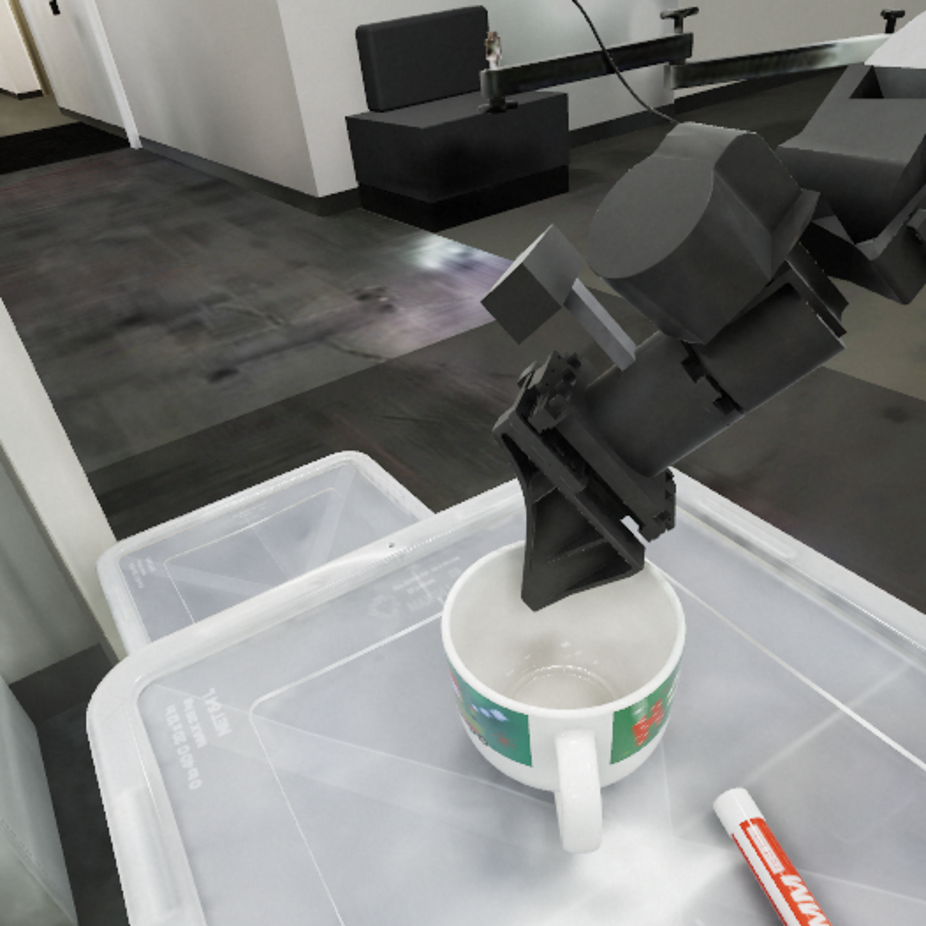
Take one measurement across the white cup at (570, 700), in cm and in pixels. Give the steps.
Real span ≈ 10.5 cm
Edges: (450, 681), (669, 716)
Span in the image = sqrt((669 - 450)^2 + (716 - 681)^2) = 222 px
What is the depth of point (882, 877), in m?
0.34
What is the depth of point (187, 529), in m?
1.16
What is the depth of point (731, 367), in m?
0.33
